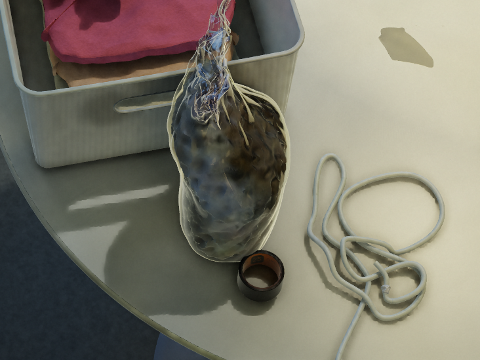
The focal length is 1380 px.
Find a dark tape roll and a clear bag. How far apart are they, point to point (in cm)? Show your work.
Dark tape roll: at (250, 261), depth ≈ 138.7 cm
Clear bag: at (224, 193), depth ≈ 130.1 cm
Gap across the image ≈ 8.0 cm
Depth gap = 138.7 − 130.1 = 8.6 cm
Total distance = √(gap across the image² + depth gap²) = √(8.0² + 8.6²) = 11.7 cm
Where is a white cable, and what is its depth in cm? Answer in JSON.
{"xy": [393, 257], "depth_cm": 139.1}
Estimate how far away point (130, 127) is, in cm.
141.7
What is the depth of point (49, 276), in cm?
259.8
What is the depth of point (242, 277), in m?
1.36
